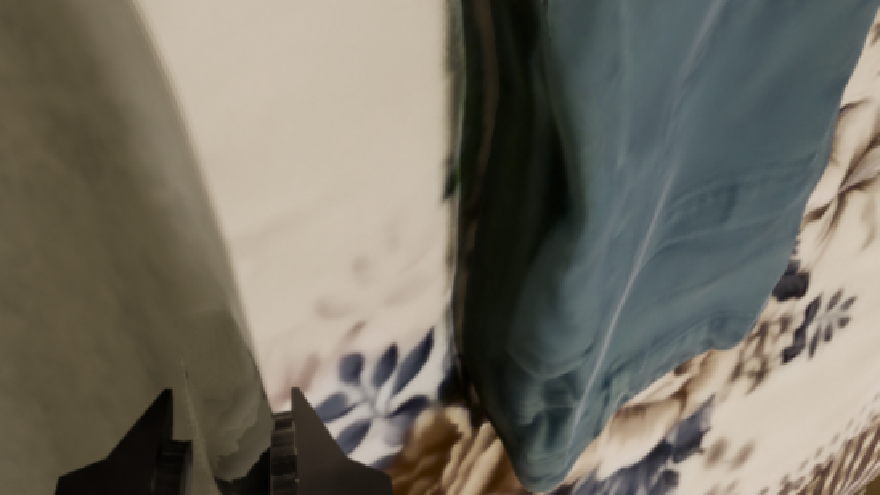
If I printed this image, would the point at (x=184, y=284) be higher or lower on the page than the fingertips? higher
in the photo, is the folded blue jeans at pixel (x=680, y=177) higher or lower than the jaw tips higher
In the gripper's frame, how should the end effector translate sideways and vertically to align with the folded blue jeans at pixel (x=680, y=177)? right: 19.1 centimeters, down: 10.1 centimeters
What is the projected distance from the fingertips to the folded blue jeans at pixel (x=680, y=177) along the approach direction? approx. 36.9 centimeters
